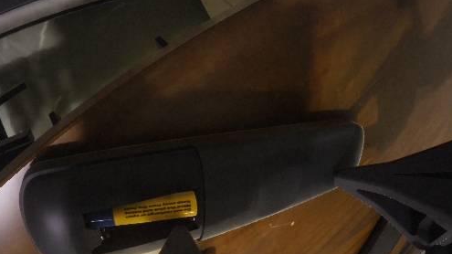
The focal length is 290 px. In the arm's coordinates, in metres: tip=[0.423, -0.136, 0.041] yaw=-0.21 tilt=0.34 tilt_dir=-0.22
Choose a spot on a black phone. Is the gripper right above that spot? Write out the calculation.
Black phone: at (380, 244)
Spot straight below the gripper: (167, 213)
Offset right in the picture ≈ 0.241 m
Offset up in the picture ≈ -0.124 m
Picture right, in the arm's axes = (cos(yaw), sin(yaw)) = (cos(-0.21), sin(-0.21)) = (0.978, -0.208)
Picture up, in the arm's axes = (-sin(yaw), cos(yaw)) = (0.208, 0.978)
Move = offset right × picture right + offset up × picture up = 0.241 × (0.978, -0.208) + (-0.124) × (0.208, 0.978) = (0.210, -0.171) m
Goal = tip + move = (0.423, -0.136) + (0.210, -0.171) = (0.633, -0.307) m
Distance to move = √(0.210² + (-0.171)²) = 0.271 m
Lined up (within 0.02 m)? 0.271 ≥ 0.02, so no
